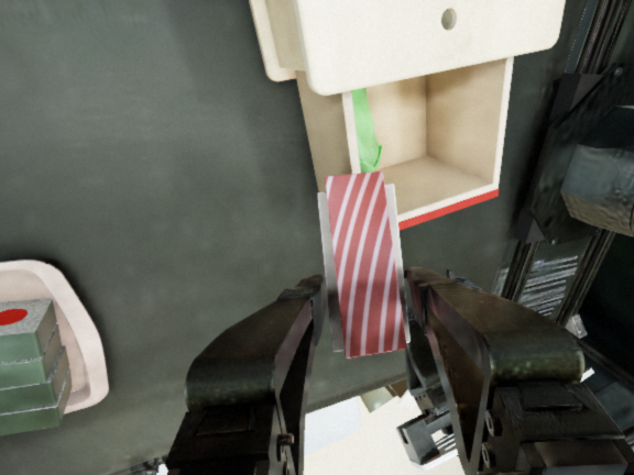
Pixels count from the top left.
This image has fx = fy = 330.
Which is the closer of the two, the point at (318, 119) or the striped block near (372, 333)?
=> The striped block near (372, 333)
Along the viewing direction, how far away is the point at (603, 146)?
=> About 298 millimeters
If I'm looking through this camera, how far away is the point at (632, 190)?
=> About 279 millimeters
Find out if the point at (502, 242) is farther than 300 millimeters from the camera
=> Yes
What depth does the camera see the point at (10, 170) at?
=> About 225 millimeters
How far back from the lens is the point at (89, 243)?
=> About 258 millimeters
